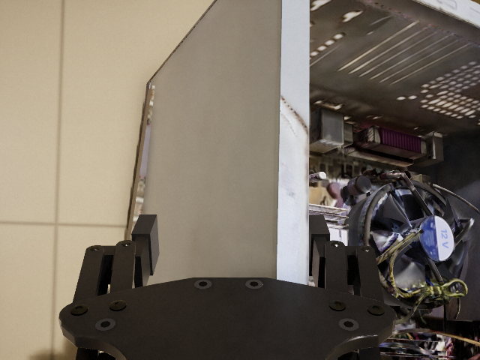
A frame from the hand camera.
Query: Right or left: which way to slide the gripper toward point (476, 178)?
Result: right
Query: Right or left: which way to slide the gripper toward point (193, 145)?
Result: left
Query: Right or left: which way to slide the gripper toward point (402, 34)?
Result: right
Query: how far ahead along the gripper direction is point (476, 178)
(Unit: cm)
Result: 20.3 centimetres
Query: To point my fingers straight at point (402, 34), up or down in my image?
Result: up
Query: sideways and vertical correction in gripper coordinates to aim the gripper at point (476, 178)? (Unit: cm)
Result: right 19.3 centimetres / down 5.2 centimetres
